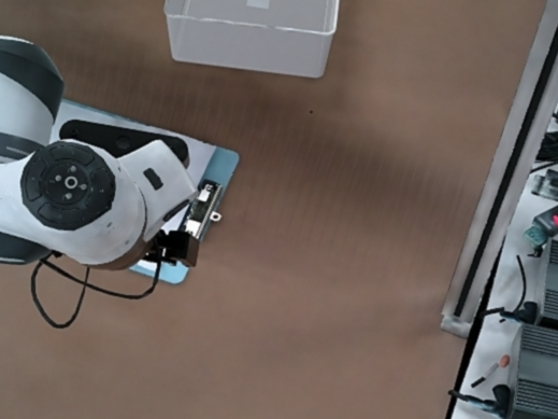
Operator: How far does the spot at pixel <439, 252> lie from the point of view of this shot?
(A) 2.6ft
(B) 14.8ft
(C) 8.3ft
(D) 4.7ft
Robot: (D)
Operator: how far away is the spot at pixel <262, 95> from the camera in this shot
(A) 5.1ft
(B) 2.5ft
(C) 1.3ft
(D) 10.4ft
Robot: (A)
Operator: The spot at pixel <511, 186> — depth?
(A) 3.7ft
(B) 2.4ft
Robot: (A)
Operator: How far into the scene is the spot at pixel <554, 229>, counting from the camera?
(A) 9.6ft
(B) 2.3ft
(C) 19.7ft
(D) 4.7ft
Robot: (D)
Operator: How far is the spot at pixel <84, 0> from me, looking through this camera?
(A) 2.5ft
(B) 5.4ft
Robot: (B)
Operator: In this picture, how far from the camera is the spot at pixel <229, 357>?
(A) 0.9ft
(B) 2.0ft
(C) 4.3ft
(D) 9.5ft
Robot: (C)
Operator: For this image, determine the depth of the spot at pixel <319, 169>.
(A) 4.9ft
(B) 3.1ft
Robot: (A)
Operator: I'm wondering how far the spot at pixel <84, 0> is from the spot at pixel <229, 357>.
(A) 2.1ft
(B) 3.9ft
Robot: (A)
